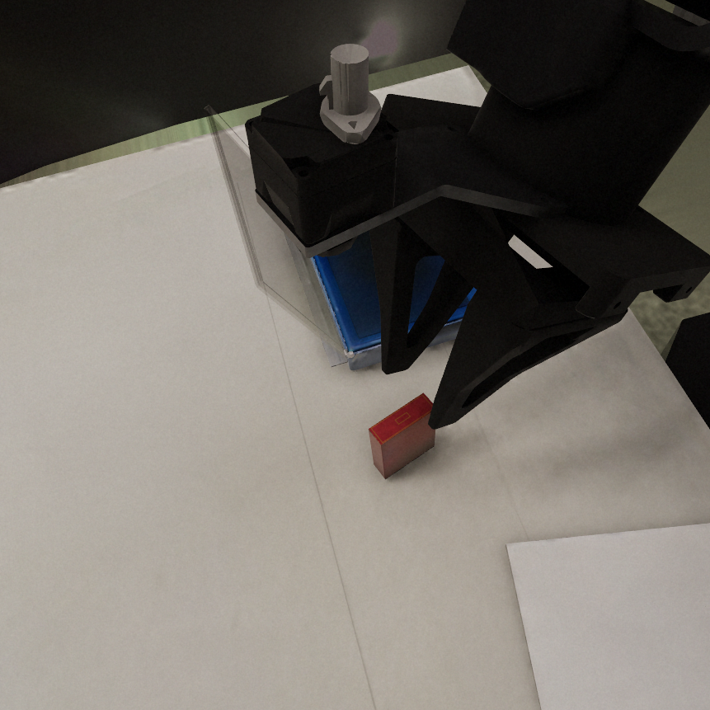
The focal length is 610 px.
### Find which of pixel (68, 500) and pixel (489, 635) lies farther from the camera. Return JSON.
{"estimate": "pixel (68, 500)"}

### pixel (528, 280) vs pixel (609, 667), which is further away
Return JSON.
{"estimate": "pixel (609, 667)"}

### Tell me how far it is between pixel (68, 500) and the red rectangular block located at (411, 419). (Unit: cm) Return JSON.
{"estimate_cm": 18.9}

